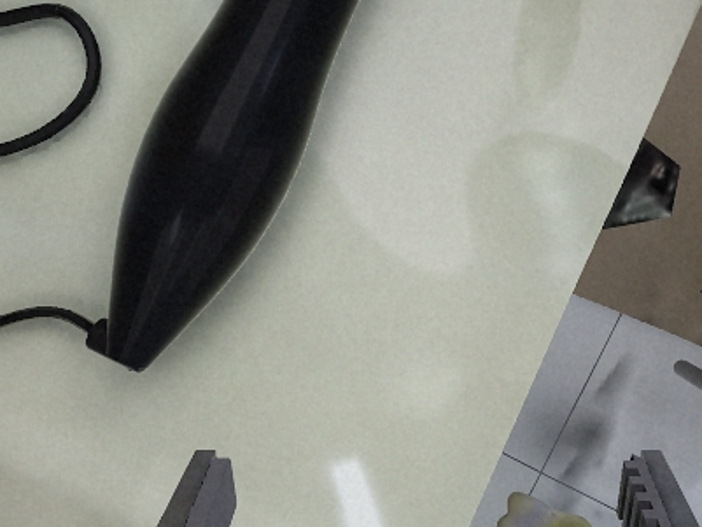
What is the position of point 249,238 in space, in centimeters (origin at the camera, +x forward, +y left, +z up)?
(22.5, 3.1, 0.7)

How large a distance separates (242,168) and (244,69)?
2.8cm

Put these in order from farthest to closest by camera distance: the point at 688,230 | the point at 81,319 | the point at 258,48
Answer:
the point at 688,230, the point at 81,319, the point at 258,48

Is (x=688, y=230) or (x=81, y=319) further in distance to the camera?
(x=688, y=230)

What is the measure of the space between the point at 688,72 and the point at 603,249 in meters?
0.271

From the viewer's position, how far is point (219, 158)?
0.690ft

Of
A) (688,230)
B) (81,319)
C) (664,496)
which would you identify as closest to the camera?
(664,496)

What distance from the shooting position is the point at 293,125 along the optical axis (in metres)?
0.219

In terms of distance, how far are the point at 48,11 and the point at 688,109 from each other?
91.0 centimetres

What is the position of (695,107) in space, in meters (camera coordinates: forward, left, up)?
(0.957, -0.477, 0.216)

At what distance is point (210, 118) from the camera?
210 mm

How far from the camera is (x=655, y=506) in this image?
0.114 meters

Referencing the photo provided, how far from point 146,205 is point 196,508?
4.48 inches

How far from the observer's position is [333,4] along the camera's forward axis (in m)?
0.218

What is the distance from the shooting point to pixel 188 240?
8.45 inches

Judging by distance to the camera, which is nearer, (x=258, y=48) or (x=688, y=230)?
(x=258, y=48)

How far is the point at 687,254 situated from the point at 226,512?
0.966 metres

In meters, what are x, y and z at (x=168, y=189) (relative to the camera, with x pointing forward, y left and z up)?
(0.212, 0.051, 0.021)

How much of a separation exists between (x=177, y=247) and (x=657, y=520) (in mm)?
150

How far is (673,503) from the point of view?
11.4 cm

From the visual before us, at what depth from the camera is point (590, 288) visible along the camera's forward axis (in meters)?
0.986

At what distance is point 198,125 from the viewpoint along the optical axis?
0.210m
